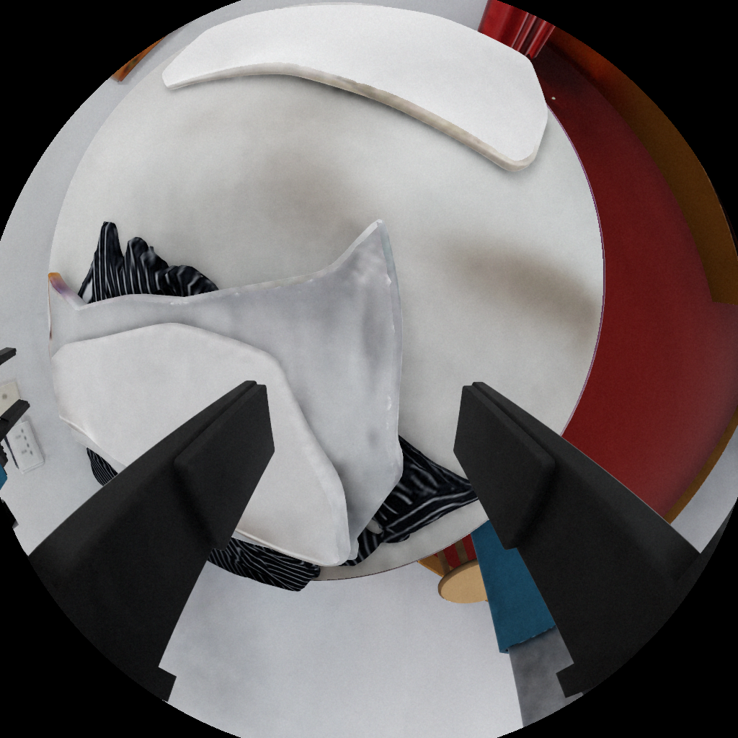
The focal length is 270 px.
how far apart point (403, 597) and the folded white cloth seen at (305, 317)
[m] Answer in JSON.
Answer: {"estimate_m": 1.170}
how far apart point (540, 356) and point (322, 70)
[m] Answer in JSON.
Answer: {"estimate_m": 0.305}
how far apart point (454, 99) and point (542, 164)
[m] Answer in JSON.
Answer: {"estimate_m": 0.090}
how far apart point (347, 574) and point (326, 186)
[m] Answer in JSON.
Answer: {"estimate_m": 0.402}
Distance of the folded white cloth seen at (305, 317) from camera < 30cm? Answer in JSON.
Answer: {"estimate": true}
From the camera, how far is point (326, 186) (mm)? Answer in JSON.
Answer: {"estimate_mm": 168}
